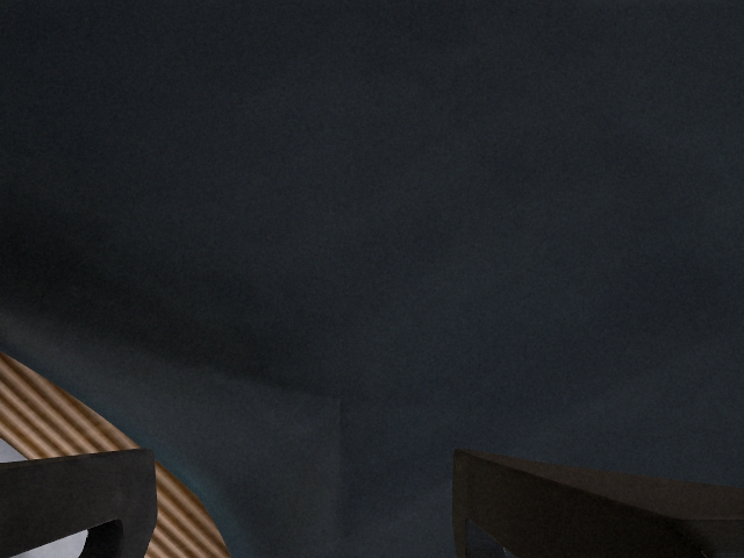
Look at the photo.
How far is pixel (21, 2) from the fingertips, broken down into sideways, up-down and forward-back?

57 millimeters to the left, 90 millimeters up, 23 millimeters forward

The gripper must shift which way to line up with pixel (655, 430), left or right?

right

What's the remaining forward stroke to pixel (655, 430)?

approximately 44 millimeters

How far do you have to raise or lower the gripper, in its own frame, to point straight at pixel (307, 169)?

57 millimeters up

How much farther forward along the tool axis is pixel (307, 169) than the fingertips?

approximately 26 millimeters

